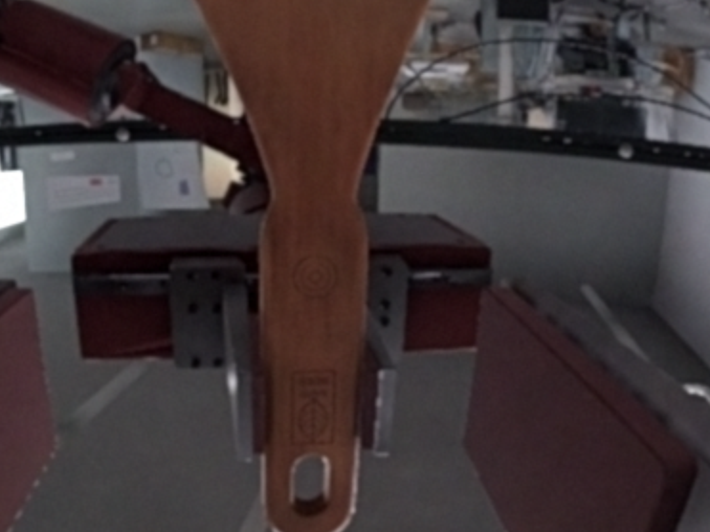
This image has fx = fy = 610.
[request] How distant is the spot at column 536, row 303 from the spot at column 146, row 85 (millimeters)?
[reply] Approx. 381 millimetres
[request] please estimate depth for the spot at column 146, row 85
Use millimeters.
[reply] Approx. 387 millimetres
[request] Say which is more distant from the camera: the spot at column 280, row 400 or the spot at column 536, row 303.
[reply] The spot at column 280, row 400
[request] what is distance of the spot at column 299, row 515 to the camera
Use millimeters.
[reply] Approx. 155 millimetres
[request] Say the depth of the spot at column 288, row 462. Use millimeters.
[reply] Approx. 150 millimetres
